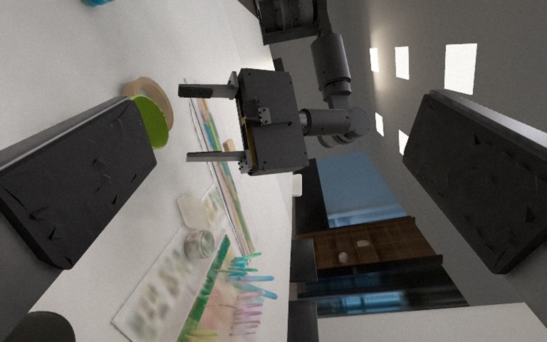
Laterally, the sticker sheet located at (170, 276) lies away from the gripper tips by 178 millimeters to the left.
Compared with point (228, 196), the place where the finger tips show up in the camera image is higher.
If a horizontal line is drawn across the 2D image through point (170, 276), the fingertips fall above it.
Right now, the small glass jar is 409 millimeters from the gripper tips.
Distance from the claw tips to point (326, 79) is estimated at 430 millimeters.
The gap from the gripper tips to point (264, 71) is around 313 millimeters.
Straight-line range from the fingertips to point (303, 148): 281 millimeters.
